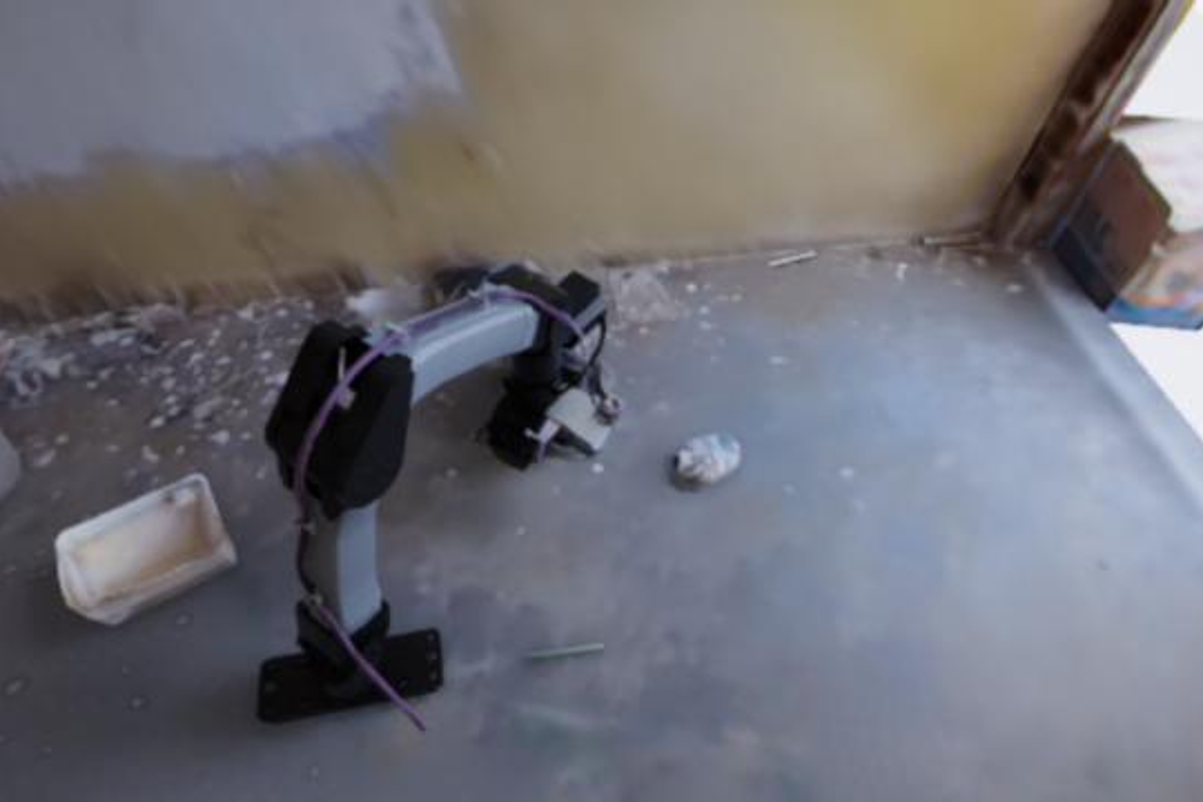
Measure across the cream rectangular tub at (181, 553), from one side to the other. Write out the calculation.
Real span: about 12.7 cm
Edges: (120, 505), (162, 601)
Span in pixels = sqrt((162 - 120)^2 + (601 - 505)^2) = 105 px
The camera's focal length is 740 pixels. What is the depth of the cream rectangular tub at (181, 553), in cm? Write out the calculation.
Depth = focal length * real span / span in pixels = 740 * 12.7 / 105 = 89.5 cm
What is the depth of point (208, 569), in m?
0.90
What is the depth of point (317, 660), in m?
0.79
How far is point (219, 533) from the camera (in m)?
0.93
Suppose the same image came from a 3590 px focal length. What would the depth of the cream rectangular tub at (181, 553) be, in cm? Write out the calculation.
Depth = focal length * real span / span in pixels = 3590 * 12.7 / 105 = 434.2 cm
